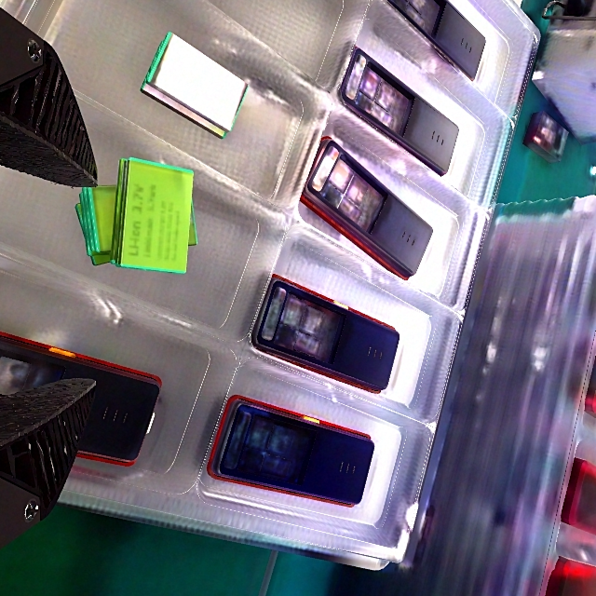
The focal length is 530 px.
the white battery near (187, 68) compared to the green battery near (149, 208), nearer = The green battery
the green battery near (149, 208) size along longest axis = 5.6 cm
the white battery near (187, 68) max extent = 5.6 cm
